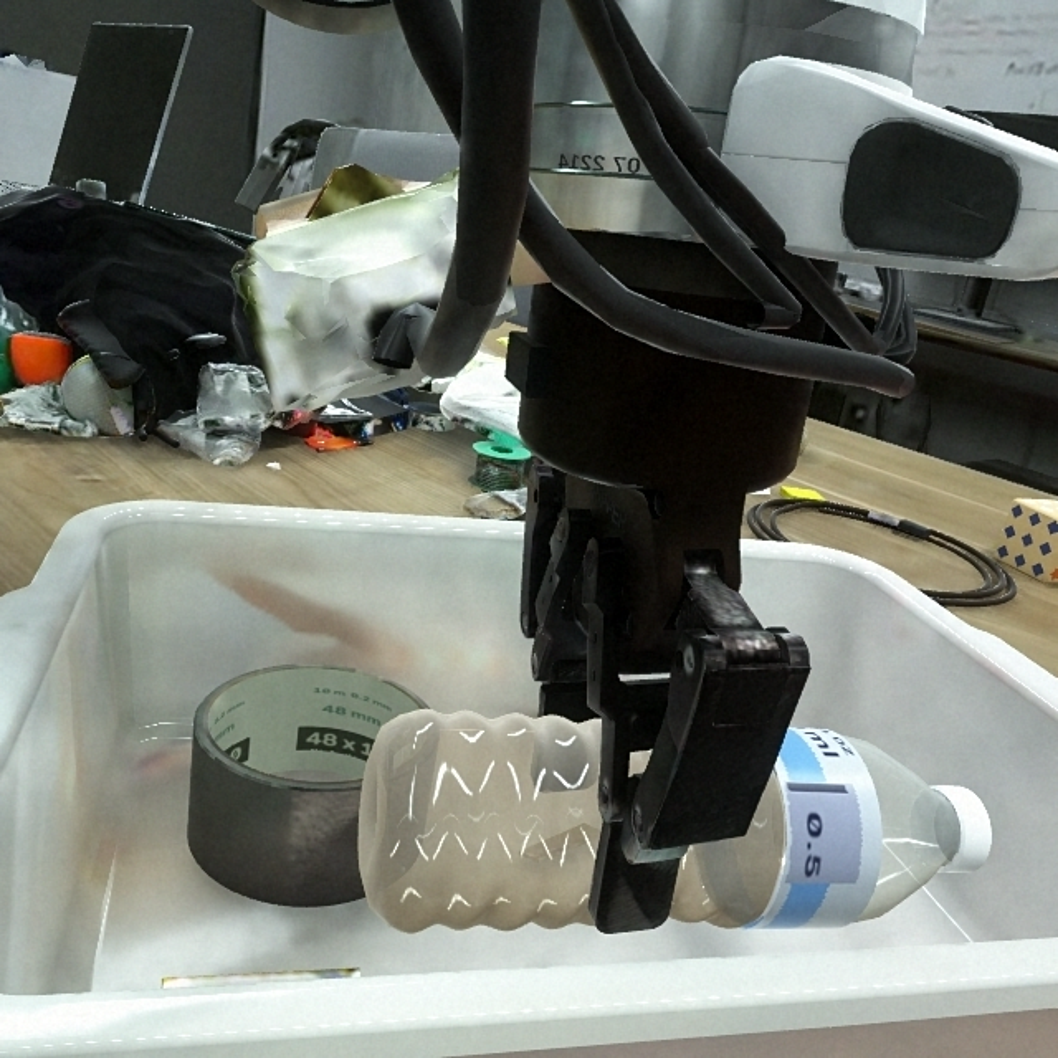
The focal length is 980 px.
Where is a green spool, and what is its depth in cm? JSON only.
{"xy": [493, 457], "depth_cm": 77.8}
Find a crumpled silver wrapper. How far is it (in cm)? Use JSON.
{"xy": [225, 427], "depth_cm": 76.1}
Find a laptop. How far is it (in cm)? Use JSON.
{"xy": [139, 106], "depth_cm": 113.5}
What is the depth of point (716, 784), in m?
0.218
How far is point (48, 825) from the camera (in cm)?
27.5
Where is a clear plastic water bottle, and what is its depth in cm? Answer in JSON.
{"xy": [425, 838], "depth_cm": 25.0}
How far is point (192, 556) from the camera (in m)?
0.393
